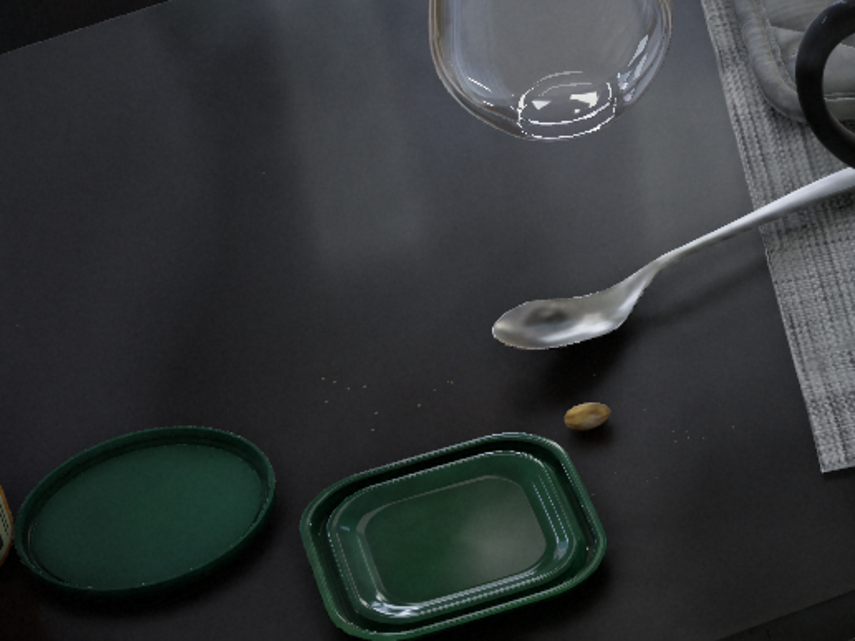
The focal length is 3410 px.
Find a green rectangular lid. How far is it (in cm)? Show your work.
Location: (463, 562)
Endpoints: (315, 578), (588, 496)
Size in pixels = sqrt((588 - 315)^2 + (578 - 496)^2) = 285 px
Actual size ≈ 9.0 cm
Distance = focal length * actual size / size in pixels = 3410 * 9.0 / 285 = 107.7 cm
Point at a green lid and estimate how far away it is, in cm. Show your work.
Location: (166, 527)
Endpoints: (18, 555), (273, 471)
Size in pixels = sqrt((273 - 18)^2 + (555 - 471)^2) = 268 px
Actual size ≈ 8.8 cm
Distance = focal length * actual size / size in pixels = 3410 * 8.8 / 268 = 112.0 cm
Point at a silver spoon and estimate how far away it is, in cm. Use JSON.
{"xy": [531, 323], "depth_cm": 116.9}
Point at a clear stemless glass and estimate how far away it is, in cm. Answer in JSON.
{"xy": [559, 17], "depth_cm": 122.3}
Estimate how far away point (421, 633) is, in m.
1.04
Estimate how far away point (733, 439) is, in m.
1.11
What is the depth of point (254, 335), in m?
1.21
